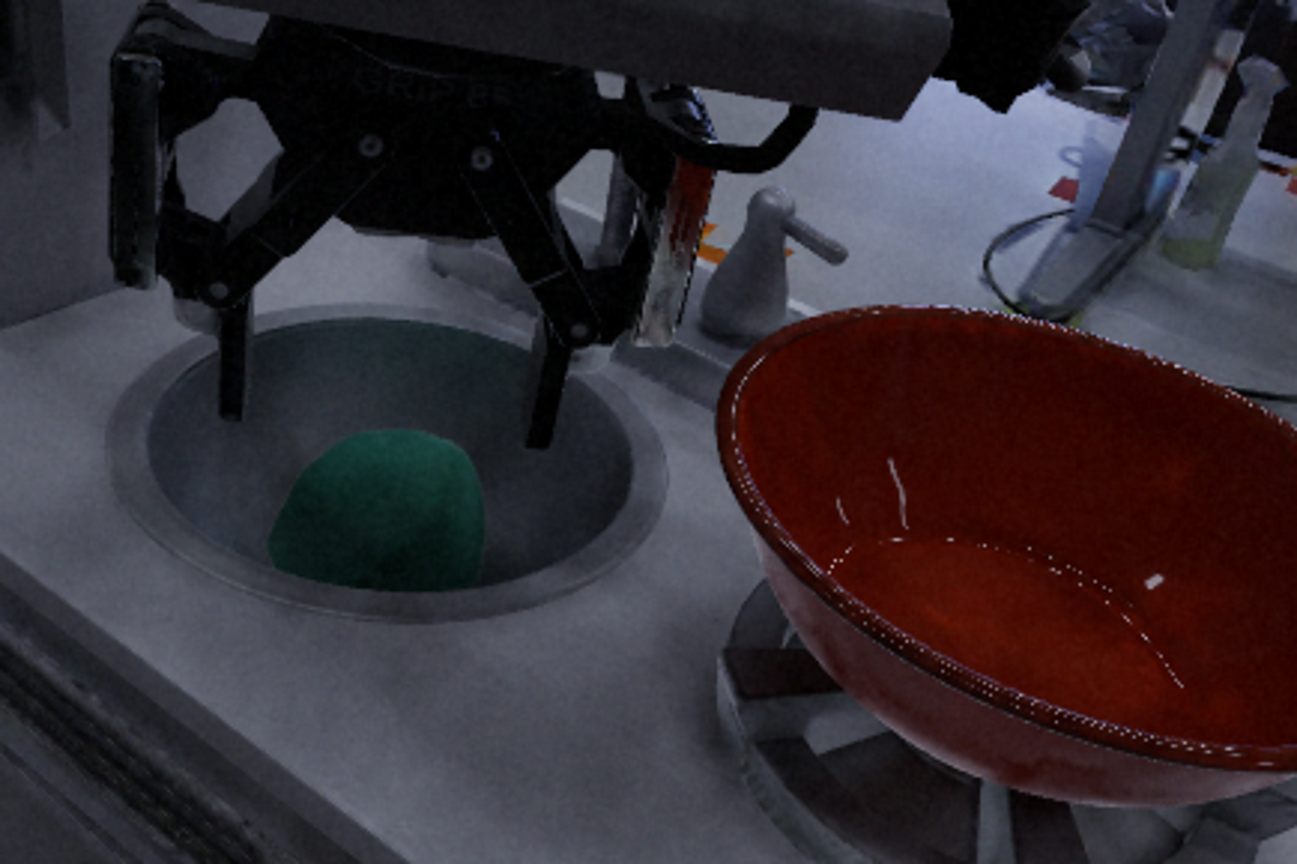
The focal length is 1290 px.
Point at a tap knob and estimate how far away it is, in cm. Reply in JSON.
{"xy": [748, 309], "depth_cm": 42.7}
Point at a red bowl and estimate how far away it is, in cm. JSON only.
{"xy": [942, 575], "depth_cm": 33.1}
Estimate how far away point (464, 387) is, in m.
0.457
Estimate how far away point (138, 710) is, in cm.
32.3
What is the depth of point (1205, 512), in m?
0.328
